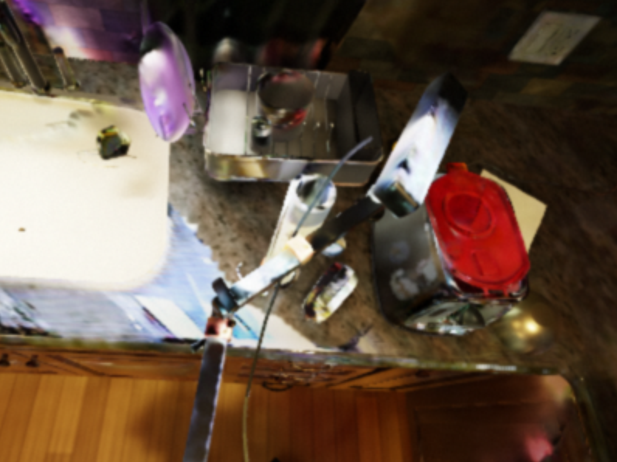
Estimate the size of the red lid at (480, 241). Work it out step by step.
Actual size ~ 20.3 cm
Opposite edges: (454, 163), (496, 289)
Size in the image = sqrt((496 - 454)**2 + (289 - 163)**2) = 133 px
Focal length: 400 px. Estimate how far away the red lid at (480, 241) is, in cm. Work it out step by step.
Distance from the camera = focal length * actual size / size in the image = 400 * 20.3 / 133 = 61.1 cm
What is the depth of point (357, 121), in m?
0.855
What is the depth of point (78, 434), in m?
1.375
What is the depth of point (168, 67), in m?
0.606
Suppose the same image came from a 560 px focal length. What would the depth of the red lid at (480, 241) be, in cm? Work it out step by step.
Distance from the camera = focal length * actual size / size in the image = 560 * 20.3 / 133 = 85.5 cm
